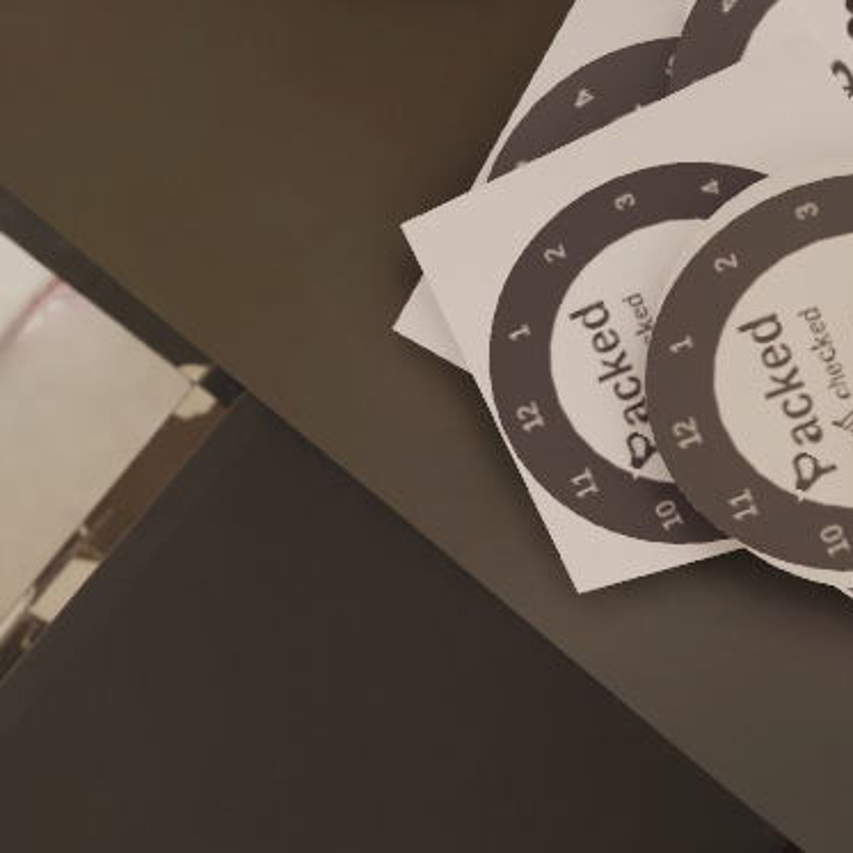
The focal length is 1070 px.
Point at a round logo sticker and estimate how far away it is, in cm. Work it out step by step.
Position in the image: (716, 399)
Edges: (800, 576), (826, 160)
Size in pixels = √((826 - 800)² + (576 - 160)²) = 417 px
True size ≈ 4.9 cm
Depth = focal length · true size / size in pixels = 1070 · 4.9 / 417 = 12.6 cm
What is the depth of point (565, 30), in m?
0.137
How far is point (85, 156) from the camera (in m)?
0.137
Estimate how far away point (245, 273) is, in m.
0.135
